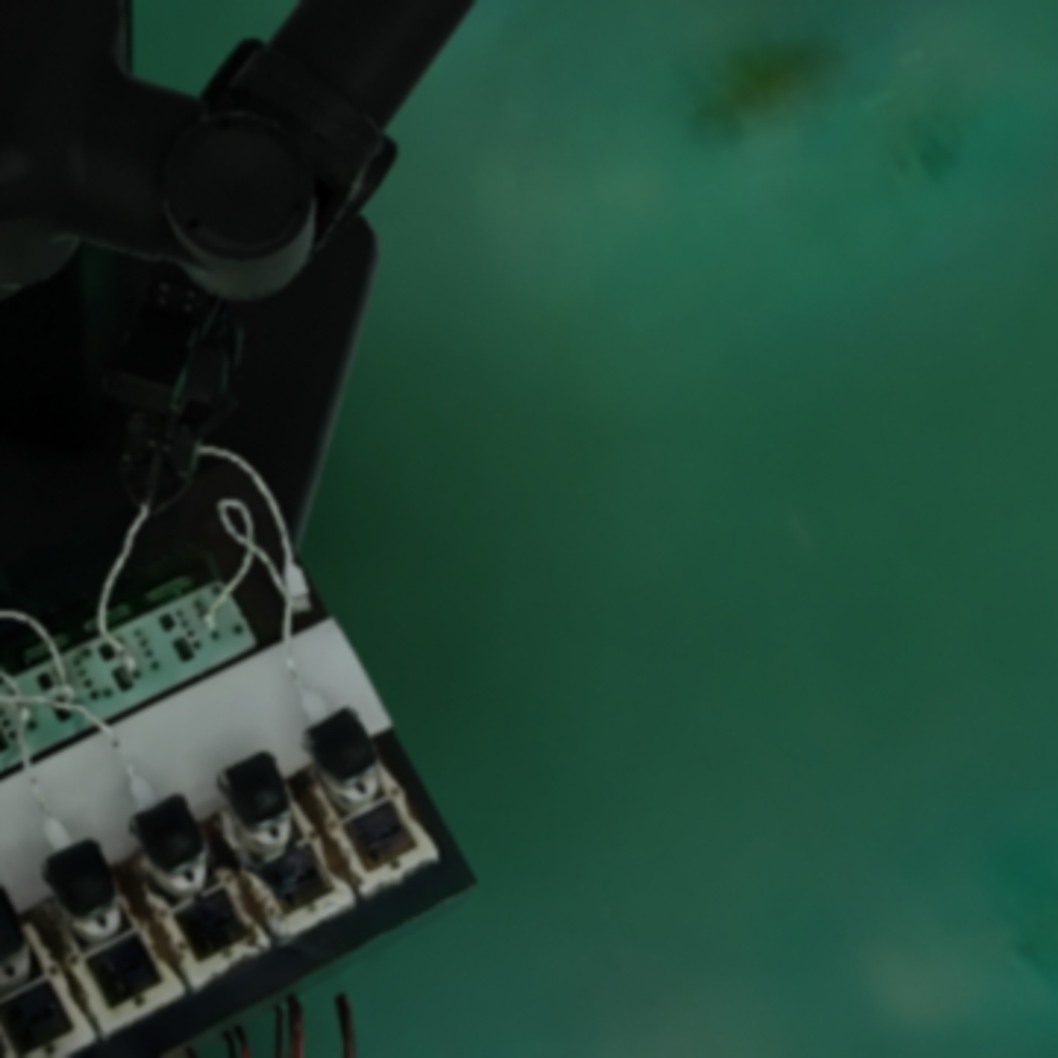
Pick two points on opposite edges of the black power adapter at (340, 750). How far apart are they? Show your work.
Physical size ≈ 5.9 cm
Edge pixels: (324, 717), (359, 787)
Apparent size = sqrt((359 - 324)^2 + (787 - 717)^2) = 78 px
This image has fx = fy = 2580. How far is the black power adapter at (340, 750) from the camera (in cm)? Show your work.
Distance = focal length * physical size / apparent size = 2580 * 5.9 / 78 = 195.2 cm
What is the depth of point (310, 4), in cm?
151.0
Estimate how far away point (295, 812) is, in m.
1.915
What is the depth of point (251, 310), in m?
2.570
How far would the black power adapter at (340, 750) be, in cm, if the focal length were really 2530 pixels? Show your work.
Distance = focal length * physical size / apparent size = 2530 * 5.9 / 78 = 191.4 cm
